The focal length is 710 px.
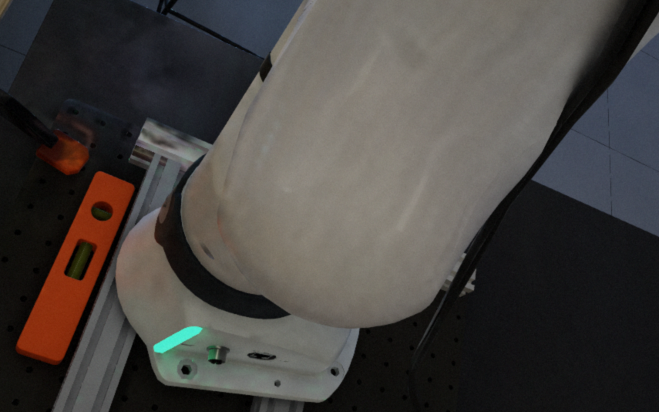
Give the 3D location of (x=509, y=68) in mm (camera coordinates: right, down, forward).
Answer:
(58, -45, 230)

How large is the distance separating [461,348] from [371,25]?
559 millimetres

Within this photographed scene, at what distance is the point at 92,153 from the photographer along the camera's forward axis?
646 mm

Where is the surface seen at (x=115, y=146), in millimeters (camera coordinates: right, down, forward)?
(-198, -54, 658)

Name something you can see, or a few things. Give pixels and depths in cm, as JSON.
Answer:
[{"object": "spirit level", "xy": [53, 319], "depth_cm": 56.1}]

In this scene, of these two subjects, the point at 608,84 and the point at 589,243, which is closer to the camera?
the point at 608,84

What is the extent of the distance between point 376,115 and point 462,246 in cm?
6.6

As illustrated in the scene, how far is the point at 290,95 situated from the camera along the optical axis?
262mm

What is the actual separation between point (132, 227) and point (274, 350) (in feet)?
0.545

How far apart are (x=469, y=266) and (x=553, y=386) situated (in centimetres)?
50.5

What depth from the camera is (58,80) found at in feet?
2.207

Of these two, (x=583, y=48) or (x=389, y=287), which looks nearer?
(x=583, y=48)

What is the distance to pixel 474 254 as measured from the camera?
1.118 feet

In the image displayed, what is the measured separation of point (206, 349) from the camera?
56.5cm

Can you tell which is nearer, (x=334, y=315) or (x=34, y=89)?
(x=334, y=315)

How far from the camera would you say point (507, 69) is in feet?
0.754

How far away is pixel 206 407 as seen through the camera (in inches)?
23.80

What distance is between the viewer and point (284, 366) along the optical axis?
59.9cm
